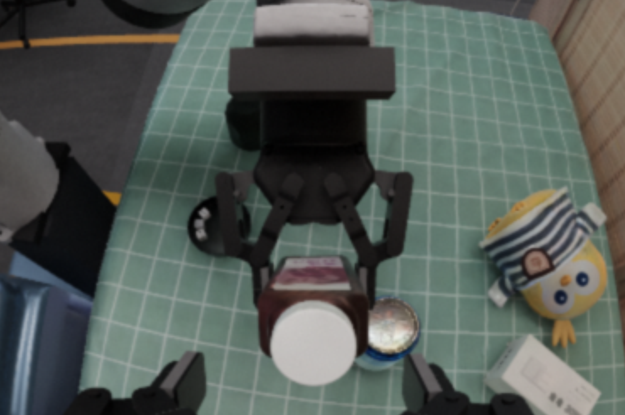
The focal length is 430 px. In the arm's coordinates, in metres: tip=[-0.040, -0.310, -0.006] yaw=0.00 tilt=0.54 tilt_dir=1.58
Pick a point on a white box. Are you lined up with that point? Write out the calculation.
White box: at (543, 388)
Where the gripper would land: (304, 371)
Gap right in the image ≈ 0.249 m
Gap up in the image ≈ -0.023 m
Image right, in the arm's axes = (cos(yaw), sin(yaw)) = (cos(0.00), sin(0.00)) = (1.000, 0.000)
Image up, in the arm's axes = (-sin(yaw), cos(yaw)) = (0.000, 1.000)
Move = gap right * image right + gap up * image up = 0.249 * (1.000, 0.000) + (-0.023) * (0.000, 1.000) = (0.249, -0.023) m
Target = tip + move = (-0.040, -0.310) + (0.249, -0.023) = (0.209, -0.333) m
Length of the move = sqrt(0.249^2 + (-0.023)^2) = 0.250 m
Lined up (within 0.02 m)? 0.250 >= 0.02, so no
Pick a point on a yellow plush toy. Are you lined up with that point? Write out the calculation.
Yellow plush toy: at (568, 272)
Where the gripper would land: (304, 371)
Gap right in the image ≈ 0.283 m
Gap up in the image ≈ 0.100 m
Image right, in the arm's axes = (cos(yaw), sin(yaw)) = (cos(0.00), sin(0.00)) = (1.000, 0.000)
Image up, in the arm's axes = (-sin(yaw), cos(yaw)) = (0.000, 1.000)
Move = gap right * image right + gap up * image up = 0.283 * (1.000, 0.000) + 0.100 * (0.000, 1.000) = (0.283, 0.100) m
Target = tip + move = (-0.040, -0.310) + (0.283, 0.100) = (0.243, -0.210) m
Length of the move = sqrt(0.283^2 + 0.100^2) = 0.300 m
Lined up (within 0.02 m)? 0.300 >= 0.02, so no
